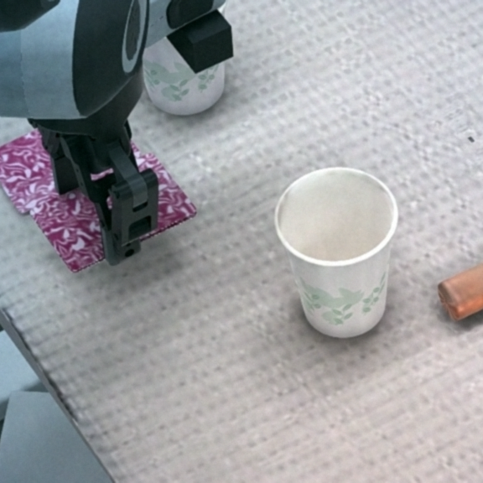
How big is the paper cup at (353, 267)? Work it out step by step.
Actual size ~ 10.3 cm
Edges: (319, 170), (374, 326)
Size in pixels = sqrt((374 - 319)**2 + (326 - 170)**2) = 165 px
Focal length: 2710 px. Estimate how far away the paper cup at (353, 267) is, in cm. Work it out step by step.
Depth = focal length * actual size / size in pixels = 2710 * 10.3 / 165 = 169.2 cm
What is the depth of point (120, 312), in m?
1.654
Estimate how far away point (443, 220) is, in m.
1.685
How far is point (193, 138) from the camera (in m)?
1.735
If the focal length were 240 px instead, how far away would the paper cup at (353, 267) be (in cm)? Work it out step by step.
Depth = focal length * actual size / size in pixels = 240 * 10.3 / 165 = 15.0 cm
